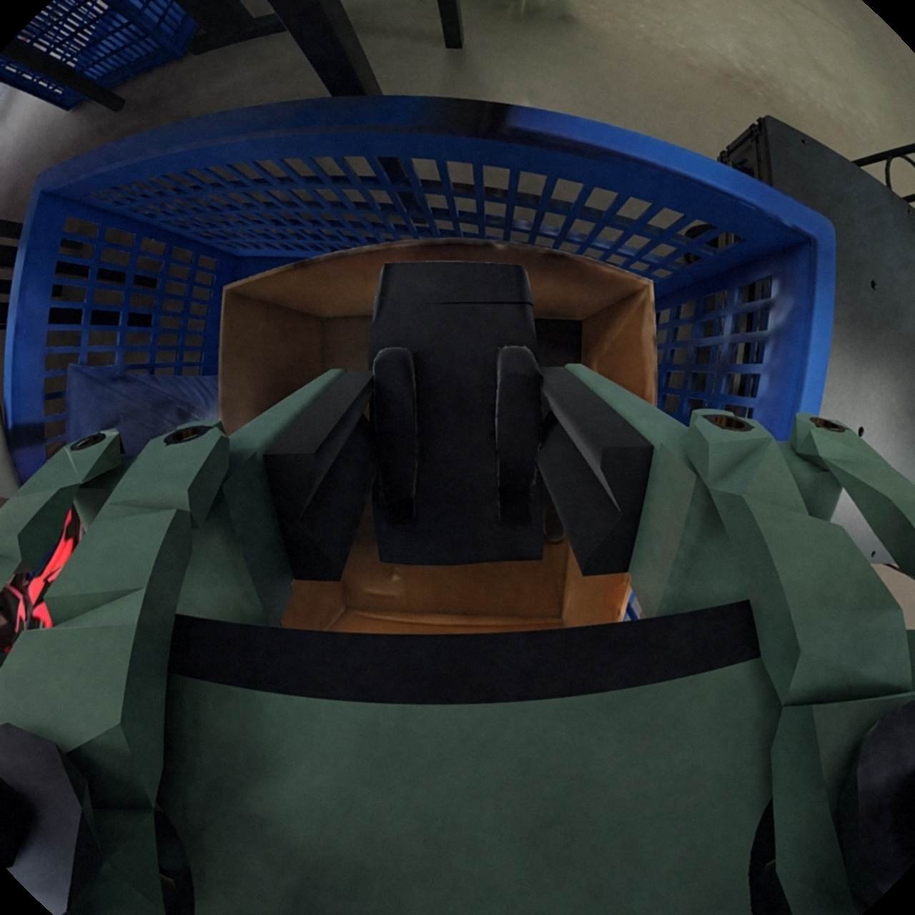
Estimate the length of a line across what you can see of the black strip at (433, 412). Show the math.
Actual size: about 3.9 cm
Edge pixels: (369, 414), (542, 411)
Size in the image = sqrt((542 - 369)^2 + (414 - 411)^2) = 173 px
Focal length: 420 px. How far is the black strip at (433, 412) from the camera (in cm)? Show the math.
Distance from the camera = focal length * actual size / size in the image = 420 * 3.9 / 173 = 9.5 cm
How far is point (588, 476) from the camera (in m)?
0.07
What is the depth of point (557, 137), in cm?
21.8
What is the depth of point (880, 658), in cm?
1.2
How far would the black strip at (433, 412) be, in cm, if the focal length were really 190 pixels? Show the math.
Distance from the camera = focal length * actual size / size in the image = 190 * 3.9 / 173 = 4.3 cm
